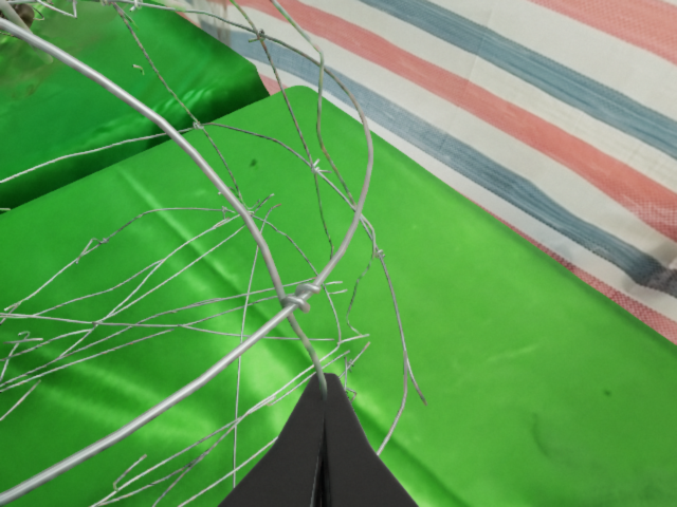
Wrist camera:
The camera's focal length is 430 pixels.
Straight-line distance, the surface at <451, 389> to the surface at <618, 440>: 10.0 centimetres.
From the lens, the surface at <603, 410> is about 26.6 centimetres away.
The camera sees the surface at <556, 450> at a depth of 24.9 centimetres.
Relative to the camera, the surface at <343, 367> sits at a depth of 27.1 centimetres.
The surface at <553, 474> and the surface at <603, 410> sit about 5.6 centimetres from each other.
